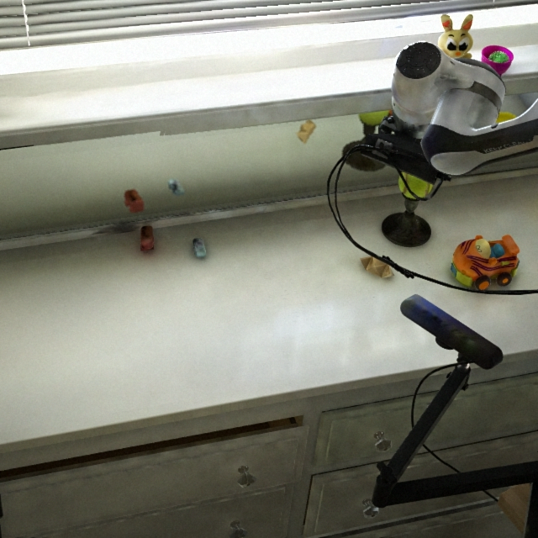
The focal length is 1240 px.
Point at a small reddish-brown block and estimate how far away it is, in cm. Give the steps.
Position in the image: (148, 246)
Edge pixels: (147, 226), (147, 250)
Size in the image = 250 - 226 = 24 px
True size ≈ 4.4 cm
Depth = focal length × true size / size in the image = 1240 × 4.4 / 24 = 227.3 cm
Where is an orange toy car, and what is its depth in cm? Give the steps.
Position in the image: (475, 256)
Edge pixels: (451, 263), (519, 261)
Size in the image = √((519 - 451)² + (263 - 261)²) = 68 px
True size ≈ 12.4 cm
Depth = focal length × true size / size in the image = 1240 × 12.4 / 68 = 226.1 cm
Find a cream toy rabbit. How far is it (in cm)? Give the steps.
Position in the image: (454, 49)
Edge pixels: (440, 35), (471, 36)
Size in the image = √((471 - 440)² + (36 - 35)²) = 31 px
True size ≈ 5.4 cm
Depth = focal length × true size / size in the image = 1240 × 5.4 / 31 = 216.0 cm
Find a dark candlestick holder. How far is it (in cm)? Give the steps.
Position in the image: (418, 231)
Edge pixels: (394, 213), (430, 237)
Size in the image = √((430 - 394)² + (237 - 213)²) = 43 px
True size ≈ 8.5 cm
Depth = focal length × true size / size in the image = 1240 × 8.5 / 43 = 245.1 cm
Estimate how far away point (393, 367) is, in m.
2.097
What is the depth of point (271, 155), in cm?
227.8
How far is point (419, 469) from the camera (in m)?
2.327
